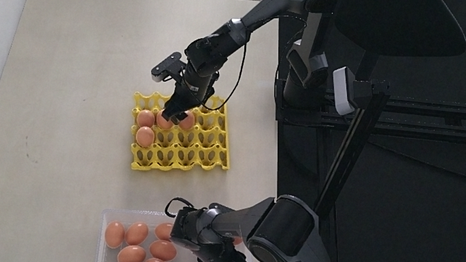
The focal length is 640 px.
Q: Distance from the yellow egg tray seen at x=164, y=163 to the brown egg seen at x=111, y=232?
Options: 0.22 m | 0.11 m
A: 0.22 m
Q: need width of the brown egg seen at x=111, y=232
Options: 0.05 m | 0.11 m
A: 0.05 m
